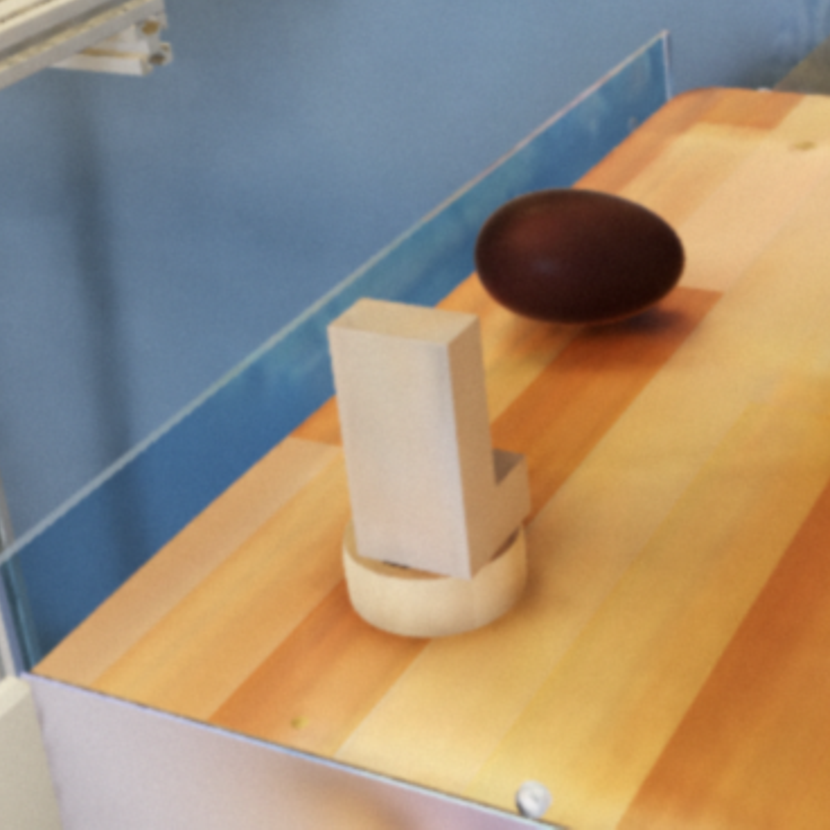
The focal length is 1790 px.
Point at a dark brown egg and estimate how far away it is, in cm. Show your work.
Location: (594, 267)
Opposite edges: (473, 257), (685, 257)
Size in pixels = 685 - 473 = 212 px
Physical size ≈ 5.9 cm
Depth = focal length · physical size / size in pixels = 1790 · 5.9 / 212 = 49.8 cm
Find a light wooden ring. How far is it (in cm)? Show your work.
Location: (393, 589)
Opposite edges: (345, 576), (525, 581)
Size in pixels = √((525 - 345)² + (581 - 576)²) = 180 px
Physical size ≈ 3.9 cm
Depth = focal length · physical size / size in pixels = 1790 · 3.9 / 180 = 38.8 cm
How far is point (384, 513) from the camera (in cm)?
38.0
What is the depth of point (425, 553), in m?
0.380
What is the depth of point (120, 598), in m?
0.411
